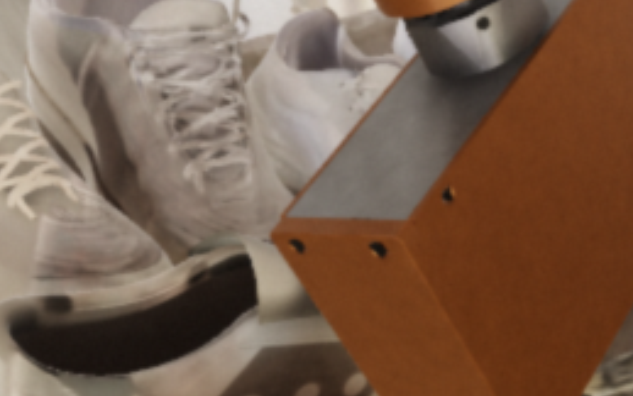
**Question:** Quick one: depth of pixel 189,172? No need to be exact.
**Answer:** 74 centimeters

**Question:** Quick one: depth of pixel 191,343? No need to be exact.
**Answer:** 62 centimeters

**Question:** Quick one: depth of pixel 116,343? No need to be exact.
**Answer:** 59 centimeters

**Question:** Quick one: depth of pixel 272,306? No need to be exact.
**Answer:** 54 centimeters

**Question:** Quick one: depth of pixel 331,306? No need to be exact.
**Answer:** 31 centimeters

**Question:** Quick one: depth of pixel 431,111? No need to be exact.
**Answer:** 31 centimeters

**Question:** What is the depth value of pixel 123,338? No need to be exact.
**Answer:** 59 centimeters

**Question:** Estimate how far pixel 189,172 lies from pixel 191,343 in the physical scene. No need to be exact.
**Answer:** 15 centimeters

